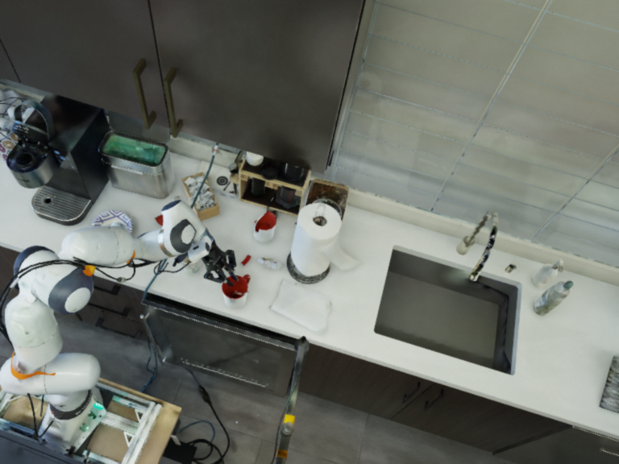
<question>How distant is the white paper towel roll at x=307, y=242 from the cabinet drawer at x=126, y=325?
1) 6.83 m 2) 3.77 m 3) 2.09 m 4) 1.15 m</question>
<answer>4)</answer>
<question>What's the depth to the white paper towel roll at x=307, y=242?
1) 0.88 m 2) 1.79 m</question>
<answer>2)</answer>
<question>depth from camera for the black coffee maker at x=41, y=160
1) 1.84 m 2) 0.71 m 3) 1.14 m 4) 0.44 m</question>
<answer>1)</answer>
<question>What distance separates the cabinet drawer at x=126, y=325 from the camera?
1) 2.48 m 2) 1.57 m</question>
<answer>1)</answer>
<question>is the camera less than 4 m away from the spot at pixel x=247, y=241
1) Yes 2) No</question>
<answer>1)</answer>
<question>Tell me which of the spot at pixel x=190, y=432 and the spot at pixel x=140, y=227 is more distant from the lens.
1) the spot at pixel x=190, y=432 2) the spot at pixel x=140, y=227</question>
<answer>1)</answer>
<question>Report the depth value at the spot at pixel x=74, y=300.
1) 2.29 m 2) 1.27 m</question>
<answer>2)</answer>
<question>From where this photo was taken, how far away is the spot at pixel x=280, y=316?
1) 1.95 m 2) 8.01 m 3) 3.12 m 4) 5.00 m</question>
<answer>1)</answer>
